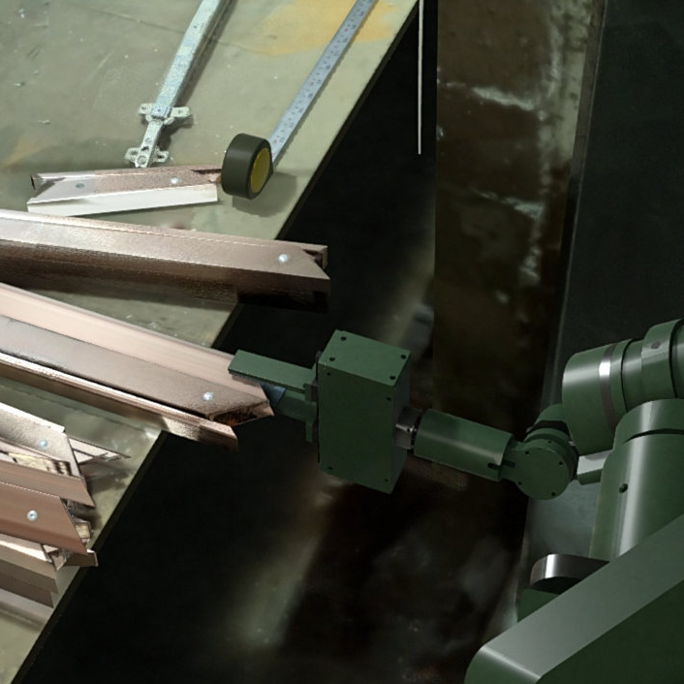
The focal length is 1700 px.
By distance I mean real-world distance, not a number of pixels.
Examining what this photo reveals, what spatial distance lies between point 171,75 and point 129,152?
0.13 meters

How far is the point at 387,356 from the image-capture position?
1470 millimetres

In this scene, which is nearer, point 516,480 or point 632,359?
point 632,359

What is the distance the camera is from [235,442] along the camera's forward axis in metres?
1.50

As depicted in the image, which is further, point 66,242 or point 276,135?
point 276,135

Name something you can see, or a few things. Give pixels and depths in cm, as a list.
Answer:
- silver bar (182, 67): 184.5 cm
- long copper profile (171, 262): 160.1 cm
- tape measure (244, 149): 168.0 cm
- short metal profile (110, 185): 170.4 cm
- brown metal profile (21, 306): 160.4 cm

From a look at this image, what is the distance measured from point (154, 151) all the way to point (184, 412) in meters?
0.36

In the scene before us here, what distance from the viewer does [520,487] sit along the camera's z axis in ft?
4.88

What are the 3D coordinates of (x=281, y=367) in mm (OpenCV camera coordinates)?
(-55, 23, 1535)

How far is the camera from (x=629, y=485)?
102.1 centimetres

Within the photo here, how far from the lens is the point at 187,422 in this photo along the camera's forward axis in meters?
1.50

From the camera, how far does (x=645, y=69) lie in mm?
1573

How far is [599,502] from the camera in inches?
41.13

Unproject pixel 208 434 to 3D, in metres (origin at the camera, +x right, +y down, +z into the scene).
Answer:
(-0.118, 0.082, 1.504)

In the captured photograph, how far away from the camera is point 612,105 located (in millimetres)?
1614

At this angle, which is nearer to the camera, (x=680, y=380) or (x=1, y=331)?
(x=680, y=380)

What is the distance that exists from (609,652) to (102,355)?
3.117ft

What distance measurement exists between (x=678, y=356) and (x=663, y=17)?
546 mm
